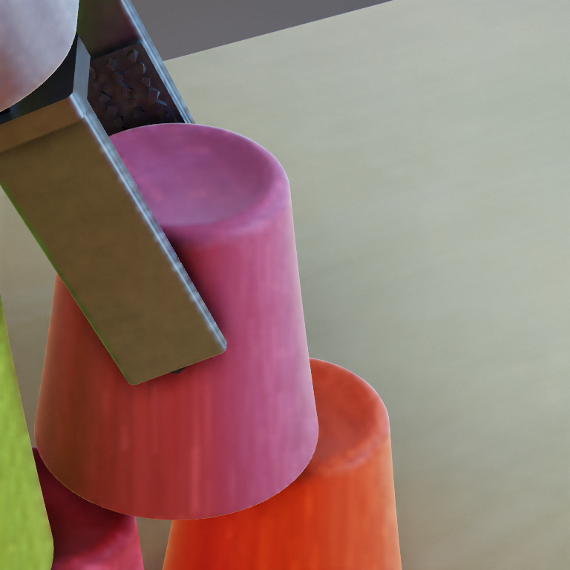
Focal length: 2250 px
From where the picture was taken, the point at (163, 292) is about 0.53 meters away.
From where the picture was taken, the point at (283, 145) is about 0.89 meters away.
From where the picture was taken, the point at (209, 510) is about 0.57 meters away.
From where the picture was taken, the point at (428, 214) is about 0.86 meters away.
From where the picture was taken, the point at (349, 142) is about 0.90 meters away.
From where the picture was taken, the point at (14, 151) is about 0.50 meters away.
In this image, the depth of the point at (358, 302) is roughly 0.81 meters.
